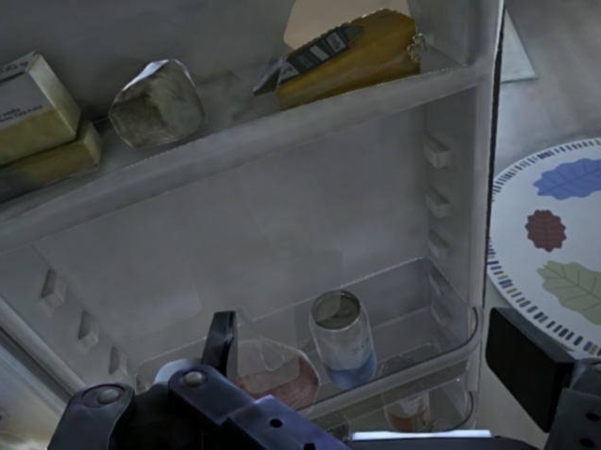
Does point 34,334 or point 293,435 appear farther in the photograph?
point 34,334

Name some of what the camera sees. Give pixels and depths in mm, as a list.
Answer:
- small wrapped cheese (151,114): 283 mm

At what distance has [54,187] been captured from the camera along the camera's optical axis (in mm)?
295

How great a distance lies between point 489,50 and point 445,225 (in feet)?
0.77

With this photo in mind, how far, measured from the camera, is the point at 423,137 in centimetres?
44.6

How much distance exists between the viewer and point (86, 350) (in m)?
0.44

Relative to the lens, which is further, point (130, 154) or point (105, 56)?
point (105, 56)

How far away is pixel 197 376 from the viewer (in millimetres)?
108

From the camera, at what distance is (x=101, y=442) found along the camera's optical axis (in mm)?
87

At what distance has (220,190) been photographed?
43.0 centimetres

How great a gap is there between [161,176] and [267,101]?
3.64 inches

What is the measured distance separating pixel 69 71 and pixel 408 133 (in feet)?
0.98

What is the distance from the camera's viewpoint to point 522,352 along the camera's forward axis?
139 millimetres

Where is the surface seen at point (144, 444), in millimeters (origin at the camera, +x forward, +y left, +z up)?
(101, 35, -49)

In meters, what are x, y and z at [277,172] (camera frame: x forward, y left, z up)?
(0.435, 0.022, 0.050)

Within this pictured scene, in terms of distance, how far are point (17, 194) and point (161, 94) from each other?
0.368ft

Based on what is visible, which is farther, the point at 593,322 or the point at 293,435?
the point at 593,322

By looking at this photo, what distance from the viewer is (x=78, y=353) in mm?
424
